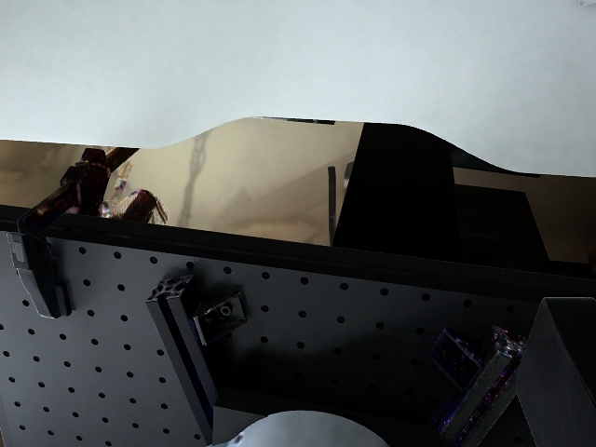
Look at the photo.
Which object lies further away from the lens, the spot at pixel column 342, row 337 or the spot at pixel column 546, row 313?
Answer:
spot at pixel column 342, row 337
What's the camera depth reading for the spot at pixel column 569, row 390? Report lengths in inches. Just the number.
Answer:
3.2
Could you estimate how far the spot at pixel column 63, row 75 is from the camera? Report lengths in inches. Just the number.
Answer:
18.0
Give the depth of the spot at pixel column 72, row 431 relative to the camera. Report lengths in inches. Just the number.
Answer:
23.4
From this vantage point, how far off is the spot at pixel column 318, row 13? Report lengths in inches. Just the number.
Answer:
16.0
